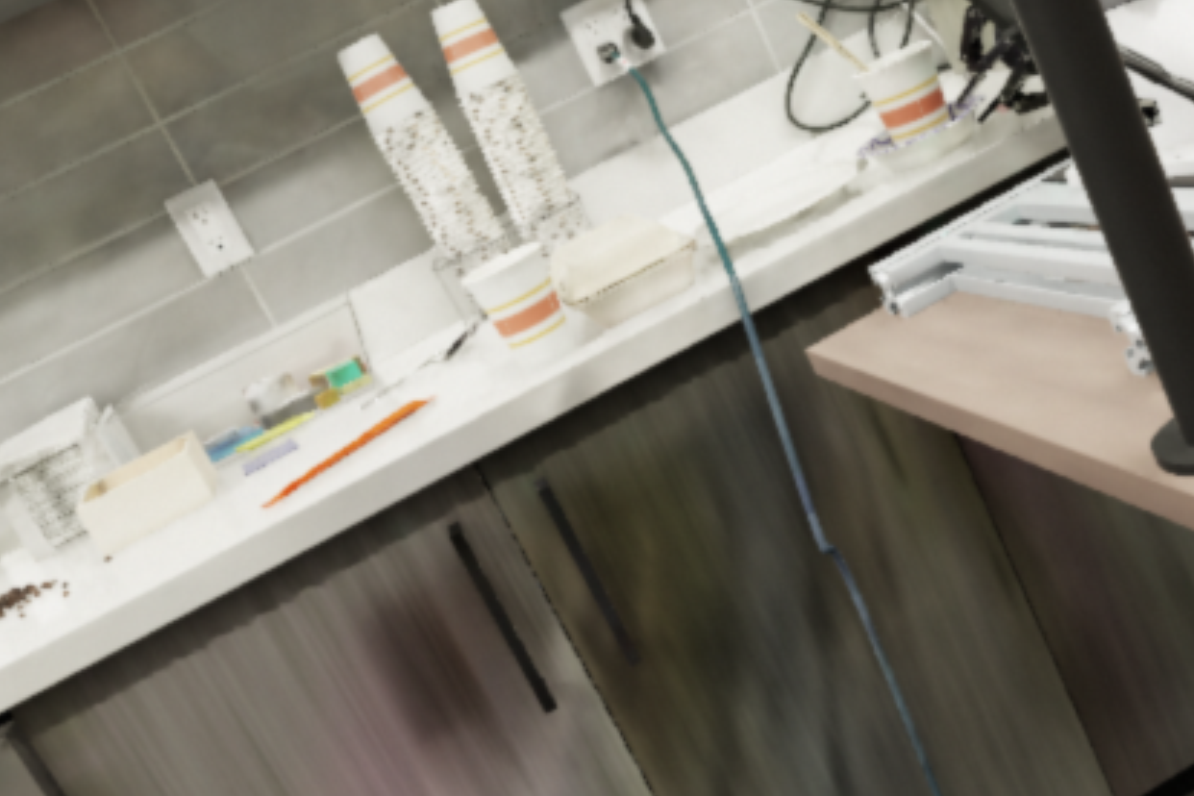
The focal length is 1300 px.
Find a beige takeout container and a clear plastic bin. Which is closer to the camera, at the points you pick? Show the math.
Beige takeout container: at (661, 266), depth ≈ 131.9 cm
Clear plastic bin: at (229, 385), depth ≈ 159.5 cm
Depths: 131.9 < 159.5
Answer: beige takeout container
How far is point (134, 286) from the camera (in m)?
1.744
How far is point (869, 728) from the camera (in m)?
1.425
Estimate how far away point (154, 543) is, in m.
1.385
